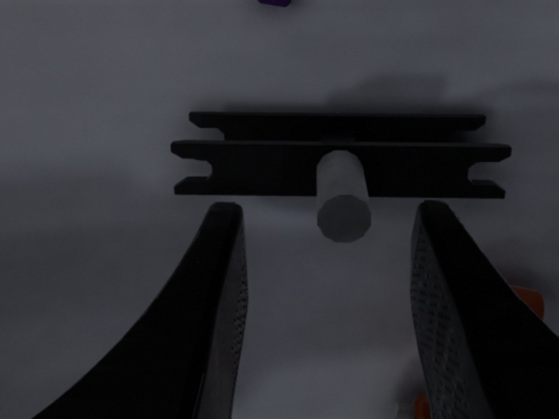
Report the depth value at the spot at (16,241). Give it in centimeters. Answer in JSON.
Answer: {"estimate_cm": 22.0}
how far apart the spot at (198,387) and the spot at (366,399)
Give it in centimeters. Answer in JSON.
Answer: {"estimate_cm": 16.6}
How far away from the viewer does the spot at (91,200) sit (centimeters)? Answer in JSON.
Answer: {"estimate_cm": 21.3}
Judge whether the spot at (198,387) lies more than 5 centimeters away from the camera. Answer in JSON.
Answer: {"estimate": true}
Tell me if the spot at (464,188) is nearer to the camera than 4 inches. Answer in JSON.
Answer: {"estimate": false}
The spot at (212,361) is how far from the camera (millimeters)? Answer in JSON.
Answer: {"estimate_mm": 98}
